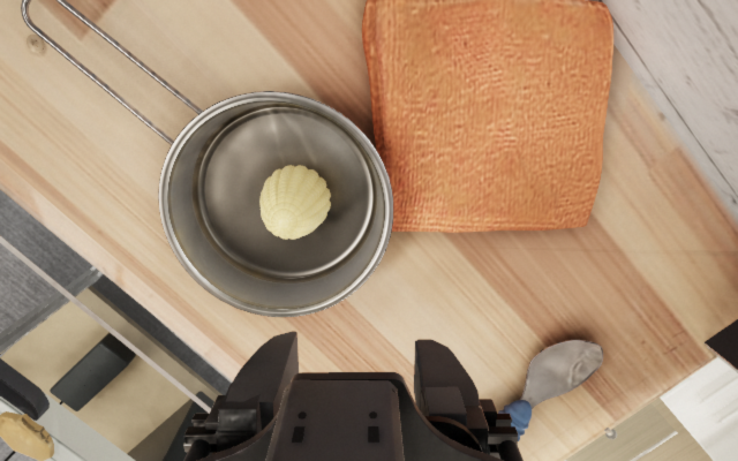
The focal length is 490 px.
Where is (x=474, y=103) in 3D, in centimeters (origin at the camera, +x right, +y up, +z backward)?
(4.5, 5.4, -20.6)

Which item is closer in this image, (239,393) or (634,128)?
(239,393)

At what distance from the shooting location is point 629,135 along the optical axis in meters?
0.221

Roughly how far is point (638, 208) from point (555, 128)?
0.062 metres

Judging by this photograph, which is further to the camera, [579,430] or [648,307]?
[579,430]

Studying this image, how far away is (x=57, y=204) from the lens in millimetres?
228

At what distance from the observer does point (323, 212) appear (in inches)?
8.36

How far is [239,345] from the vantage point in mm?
252

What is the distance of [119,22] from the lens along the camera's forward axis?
8.05 inches

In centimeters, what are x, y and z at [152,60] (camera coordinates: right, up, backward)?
(-9.3, 7.3, -20.9)

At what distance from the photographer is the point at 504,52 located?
7.80 inches

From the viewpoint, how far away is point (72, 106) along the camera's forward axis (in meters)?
0.215

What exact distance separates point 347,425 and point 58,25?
20.8 cm

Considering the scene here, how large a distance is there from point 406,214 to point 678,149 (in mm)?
129

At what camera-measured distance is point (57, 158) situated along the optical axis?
22.2 centimetres

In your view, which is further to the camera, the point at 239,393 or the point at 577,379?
the point at 577,379
